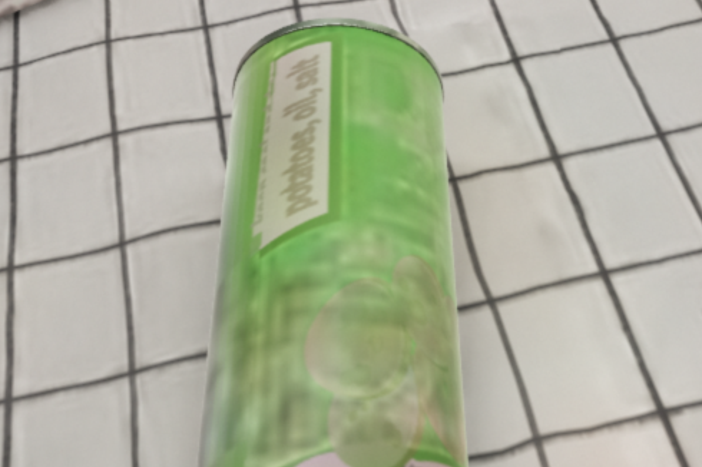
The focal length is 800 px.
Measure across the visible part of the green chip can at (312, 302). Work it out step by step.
True size ≈ 6.1 cm
Endpoints: (213, 302), (457, 302)
Apparent size = 457 - 213 = 244 px
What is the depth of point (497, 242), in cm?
26.4
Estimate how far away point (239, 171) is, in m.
0.214
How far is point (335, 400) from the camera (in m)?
0.170
